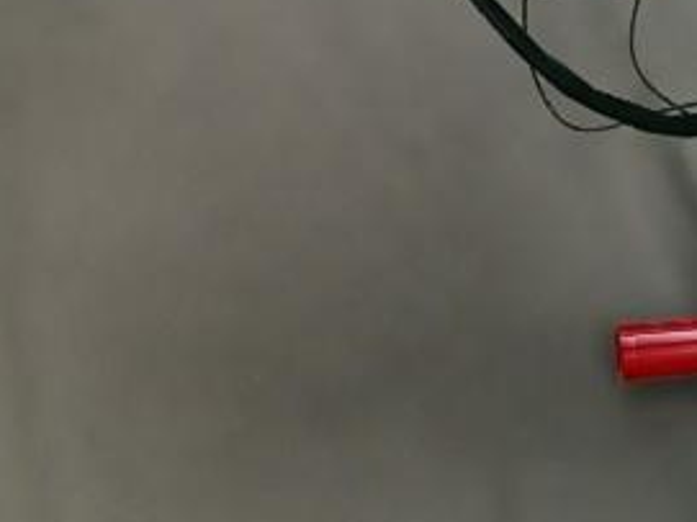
Query: Which is farther out, the spot at (667, 279) or the spot at (608, 106)?
Result: The spot at (667, 279)
Query: Please tell me the depth of the spot at (603, 243) as seen from the camera. [cm]
Result: 87.4 cm
Query: Depth reading at the spot at (327, 96) in cm?
Result: 93.3 cm
